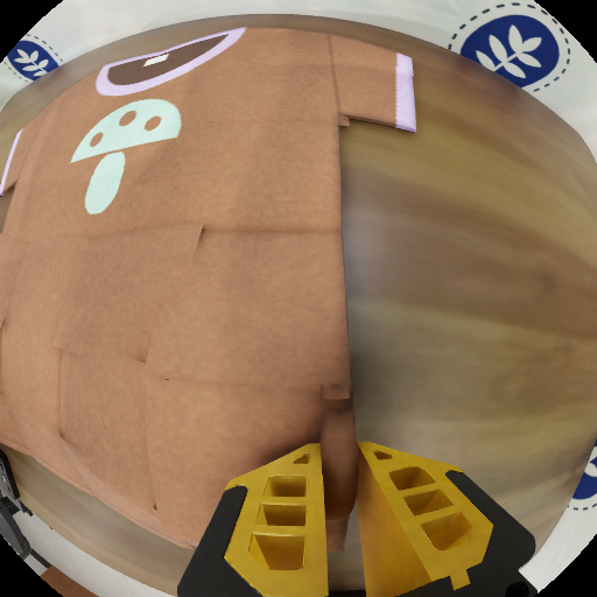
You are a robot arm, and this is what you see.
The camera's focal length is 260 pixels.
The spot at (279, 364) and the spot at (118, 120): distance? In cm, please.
21.6

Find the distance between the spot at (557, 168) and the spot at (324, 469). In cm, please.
31.9

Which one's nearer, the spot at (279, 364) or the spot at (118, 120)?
spot at (279, 364)

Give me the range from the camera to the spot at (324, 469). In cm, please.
6.9

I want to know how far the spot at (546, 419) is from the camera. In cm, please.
12.7

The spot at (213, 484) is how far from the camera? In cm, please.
8.2

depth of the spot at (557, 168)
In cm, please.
14.4

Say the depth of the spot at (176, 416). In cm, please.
8.8

